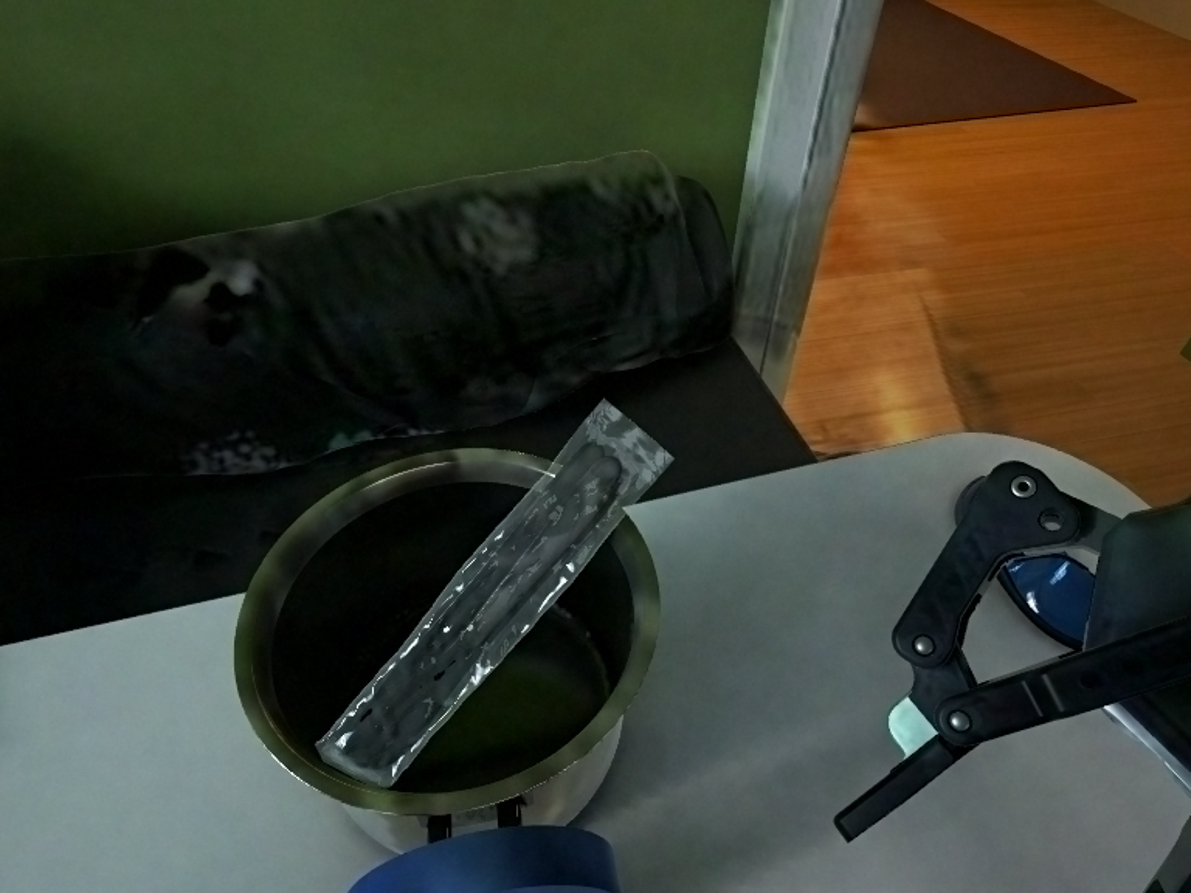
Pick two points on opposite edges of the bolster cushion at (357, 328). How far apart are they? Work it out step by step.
Physical size ≈ 26.5 cm
Endpoints: (336, 209), (377, 438)
Size in the image = √((377 - 336)² + (438 - 209)²) = 233 px
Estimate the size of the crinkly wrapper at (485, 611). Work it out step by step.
Physical size ≈ 20.4 cm
Endpoints: (349, 774), (639, 428)
Size in the image = √((639 - 349)² + (774 - 428)²) = 451 px
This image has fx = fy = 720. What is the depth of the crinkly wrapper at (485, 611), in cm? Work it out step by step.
Distance from the camera = focal length · physical size / size in the image = 720 · 20.4 / 451 = 32.6 cm
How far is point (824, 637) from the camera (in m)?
0.403
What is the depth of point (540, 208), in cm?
77.4
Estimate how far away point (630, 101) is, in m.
0.863
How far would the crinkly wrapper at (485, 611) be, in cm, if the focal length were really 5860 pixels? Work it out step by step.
Distance from the camera = focal length · physical size / size in the image = 5860 · 20.4 / 451 = 265.1 cm
